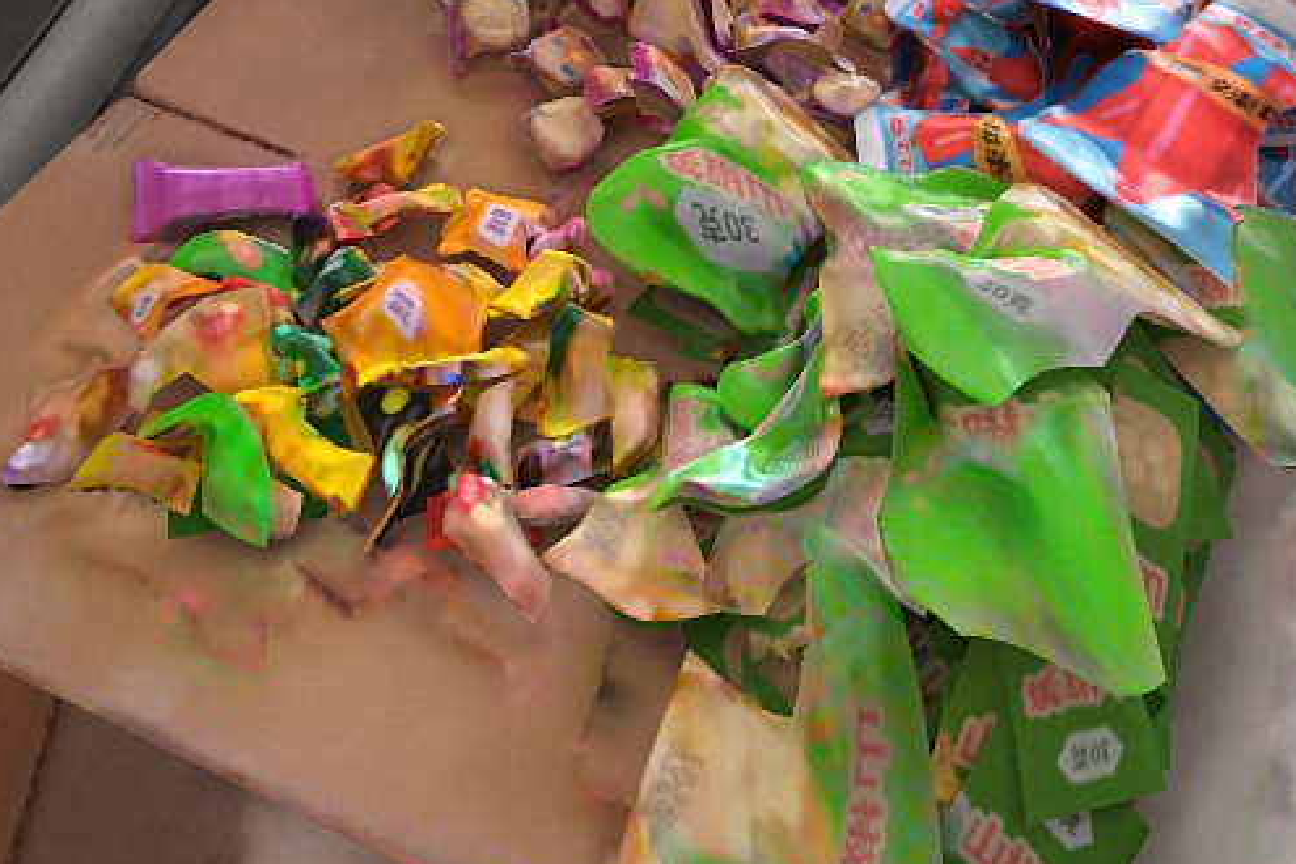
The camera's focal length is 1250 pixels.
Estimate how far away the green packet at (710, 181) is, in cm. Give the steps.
True span ≈ 10.1 cm
Opposite edges: (647, 149), (816, 236)
Span in pixels = √((816 - 647)² + (236 - 149)²) = 190 px
Distance = focal length · true span / span in pixels = 1250 · 10.1 / 190 = 66.4 cm
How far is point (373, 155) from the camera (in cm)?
67.5
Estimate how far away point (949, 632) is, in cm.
48.8
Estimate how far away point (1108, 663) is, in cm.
46.1
